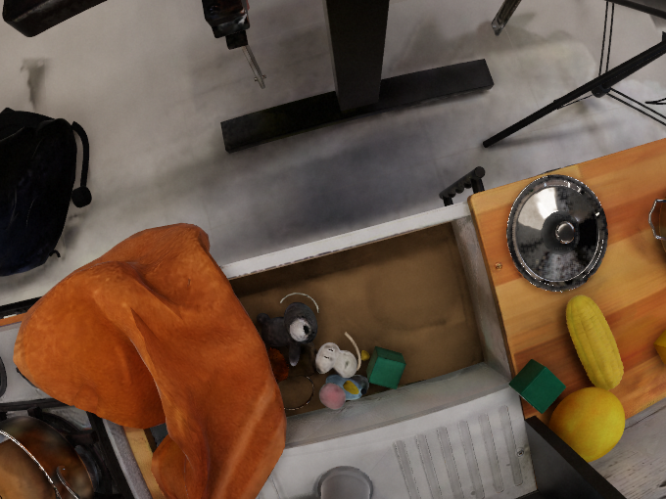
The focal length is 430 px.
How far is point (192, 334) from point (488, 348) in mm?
275

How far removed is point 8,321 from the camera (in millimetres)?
350

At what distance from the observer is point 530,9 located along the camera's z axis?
2.909 feet

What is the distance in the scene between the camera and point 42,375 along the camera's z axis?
30.1cm

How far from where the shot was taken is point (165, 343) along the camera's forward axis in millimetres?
321

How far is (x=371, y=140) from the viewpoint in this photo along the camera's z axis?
0.905 metres

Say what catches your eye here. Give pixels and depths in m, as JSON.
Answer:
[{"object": "orange towel", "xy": [168, 344], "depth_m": 0.323}, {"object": "steel pot lid", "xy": [543, 224], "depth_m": 0.321}, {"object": "green cube", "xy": [537, 383], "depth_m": 0.296}]

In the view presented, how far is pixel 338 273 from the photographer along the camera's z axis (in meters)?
0.423

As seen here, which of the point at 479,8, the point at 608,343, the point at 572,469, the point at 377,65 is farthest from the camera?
the point at 479,8

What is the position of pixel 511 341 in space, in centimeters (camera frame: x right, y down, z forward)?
(14.4, 7.8, 32.6)

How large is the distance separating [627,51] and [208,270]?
1168mm

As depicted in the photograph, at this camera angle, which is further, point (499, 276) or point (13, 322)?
point (13, 322)

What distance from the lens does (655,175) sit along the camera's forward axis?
0.319m

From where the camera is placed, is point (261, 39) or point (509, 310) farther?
point (261, 39)

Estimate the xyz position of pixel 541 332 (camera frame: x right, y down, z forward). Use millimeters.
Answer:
(171, 72, 324)

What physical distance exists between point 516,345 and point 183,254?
0.943 ft

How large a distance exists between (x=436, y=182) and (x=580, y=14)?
0.636 metres

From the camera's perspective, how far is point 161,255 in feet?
1.212
